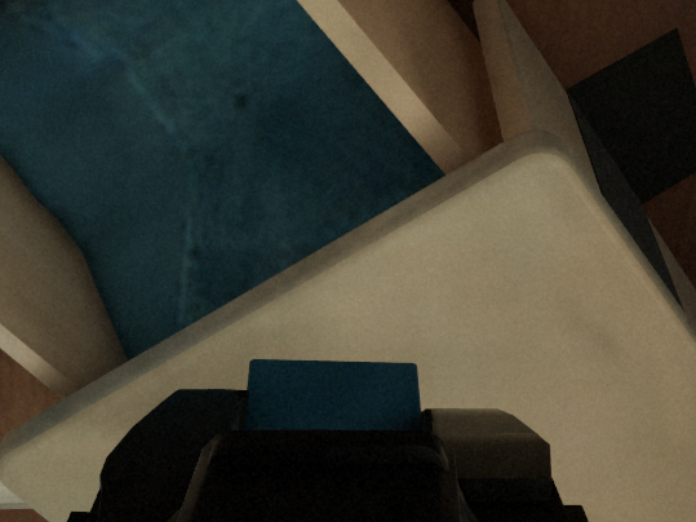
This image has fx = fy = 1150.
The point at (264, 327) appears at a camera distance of nine inches.
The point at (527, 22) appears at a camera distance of twelve inches.
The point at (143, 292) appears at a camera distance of eleven inches.
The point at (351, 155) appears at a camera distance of eleven inches.
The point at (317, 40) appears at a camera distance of ten inches.
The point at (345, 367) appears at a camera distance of eight inches.
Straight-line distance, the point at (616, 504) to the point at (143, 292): five inches.
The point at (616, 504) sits eleven inches from the camera.
